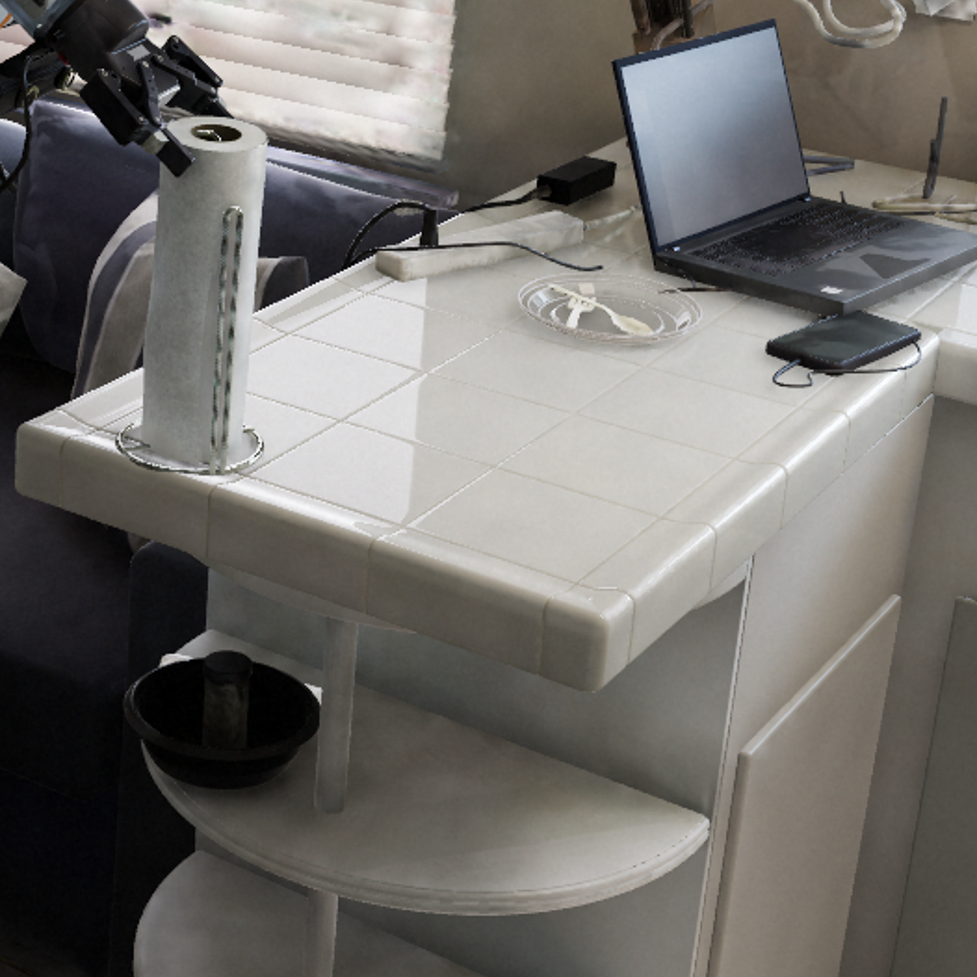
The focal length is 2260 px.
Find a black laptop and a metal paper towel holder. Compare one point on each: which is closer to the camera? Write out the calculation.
Black laptop: pixel (721, 145), depth ≈ 253.3 cm
Metal paper towel holder: pixel (220, 470), depth ≈ 189.6 cm
Compare the depths: 189.6 < 253.3
Closer to the camera: metal paper towel holder
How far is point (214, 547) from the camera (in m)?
1.876
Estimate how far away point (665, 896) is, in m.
2.070
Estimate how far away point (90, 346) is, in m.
2.921
